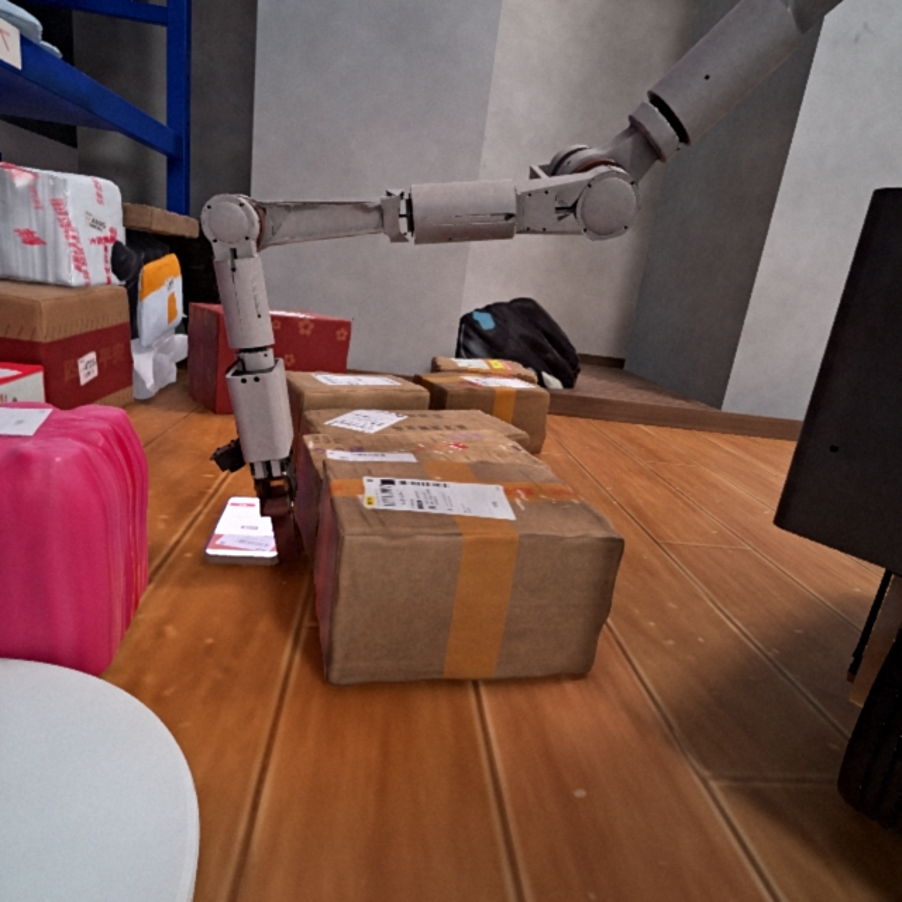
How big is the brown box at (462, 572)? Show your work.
True size ~ 25.3 cm
Edges: (314, 572), (616, 572)
Size in pixels = 616 - 314 = 302 px
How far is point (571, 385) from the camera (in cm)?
167.2
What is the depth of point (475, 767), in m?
0.408
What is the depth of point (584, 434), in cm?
142.0
